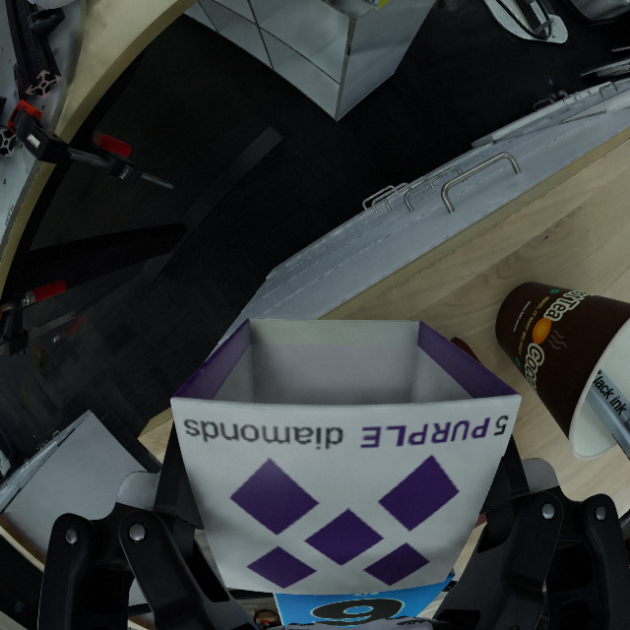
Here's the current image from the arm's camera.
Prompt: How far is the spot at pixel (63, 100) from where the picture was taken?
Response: The camera is 15.0 cm from the spot at pixel (63, 100).

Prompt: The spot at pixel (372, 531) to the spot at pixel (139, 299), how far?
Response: About 127.8 cm.

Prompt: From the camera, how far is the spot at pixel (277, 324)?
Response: Maybe 13.6 cm.

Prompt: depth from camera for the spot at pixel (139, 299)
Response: Depth: 111.0 cm.

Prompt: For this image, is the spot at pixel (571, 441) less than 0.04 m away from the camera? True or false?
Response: false

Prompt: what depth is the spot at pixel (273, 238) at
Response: The spot at pixel (273, 238) sits about 103.4 cm away.

